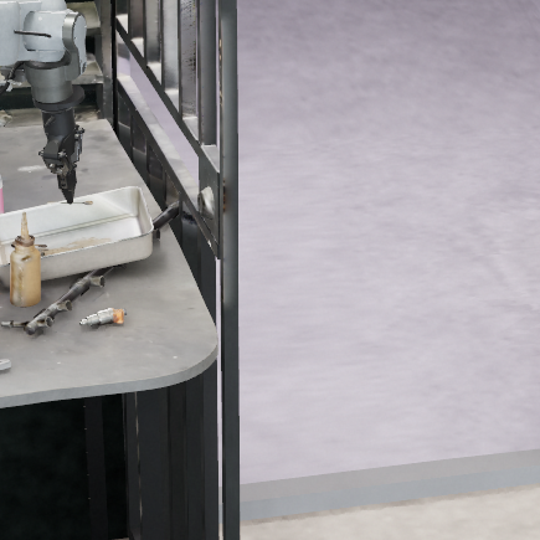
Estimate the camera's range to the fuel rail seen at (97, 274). 4.11 meters
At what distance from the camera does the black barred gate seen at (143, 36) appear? 4.51 meters
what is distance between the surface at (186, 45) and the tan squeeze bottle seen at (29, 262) 0.47 meters
